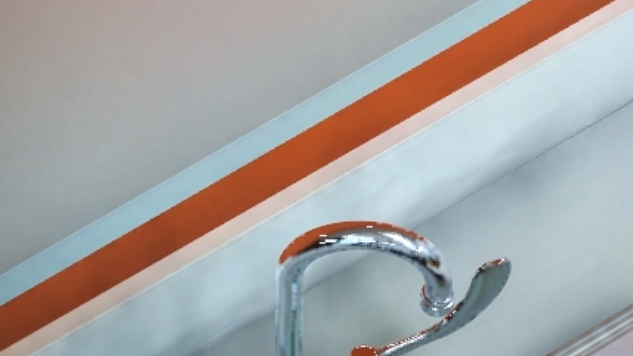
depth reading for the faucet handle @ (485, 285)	2.7 m
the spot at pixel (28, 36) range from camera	2.3 m
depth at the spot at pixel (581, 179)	2.8 m
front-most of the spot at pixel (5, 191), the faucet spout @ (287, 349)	the spot at pixel (5, 191)
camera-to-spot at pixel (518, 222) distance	2.8 m
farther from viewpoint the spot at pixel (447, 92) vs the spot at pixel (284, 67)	the spot at pixel (447, 92)
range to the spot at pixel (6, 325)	2.6 m
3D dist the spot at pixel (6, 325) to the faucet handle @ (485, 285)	0.3 m
